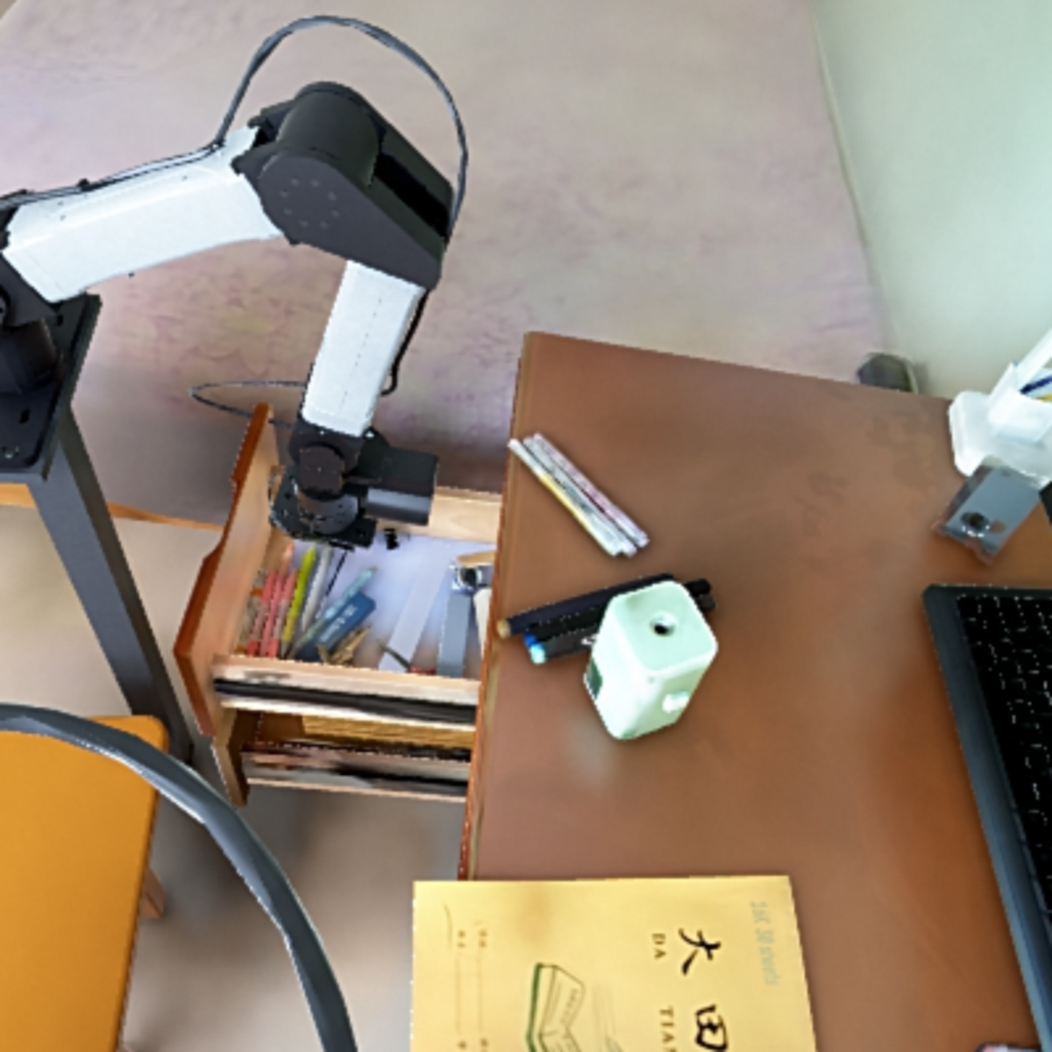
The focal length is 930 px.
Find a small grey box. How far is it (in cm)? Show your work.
Position in the image: (998, 503)
Opposite edges: (962, 544), (1017, 471)
Size in the image = √((1017 - 962)² + (544 - 471)²) = 91 px
Real size ≈ 8.1 cm
Distance from the camera = focal length × real size / size in the image = 930 × 8.1 / 91 = 82.8 cm
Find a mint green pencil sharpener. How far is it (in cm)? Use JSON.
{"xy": [637, 653], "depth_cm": 61.0}
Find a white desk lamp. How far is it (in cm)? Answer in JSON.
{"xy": [1040, 453], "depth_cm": 92.3}
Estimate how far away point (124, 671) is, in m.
1.114
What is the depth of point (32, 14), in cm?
157.7
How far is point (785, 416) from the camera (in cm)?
92.3
